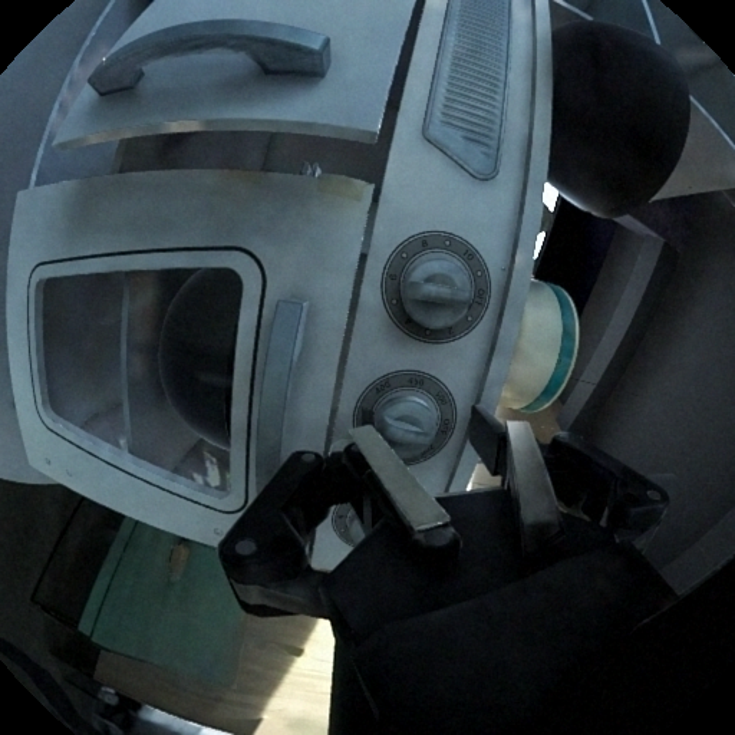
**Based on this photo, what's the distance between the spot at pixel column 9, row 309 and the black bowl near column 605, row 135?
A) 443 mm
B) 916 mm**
A

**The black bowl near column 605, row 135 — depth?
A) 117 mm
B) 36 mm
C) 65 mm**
A

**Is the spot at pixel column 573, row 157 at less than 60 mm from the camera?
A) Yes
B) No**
B

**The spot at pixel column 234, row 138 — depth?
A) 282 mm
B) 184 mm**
A

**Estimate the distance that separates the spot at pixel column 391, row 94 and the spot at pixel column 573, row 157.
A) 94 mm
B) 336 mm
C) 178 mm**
B

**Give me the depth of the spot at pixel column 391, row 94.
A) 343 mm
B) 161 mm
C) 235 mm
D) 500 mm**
A

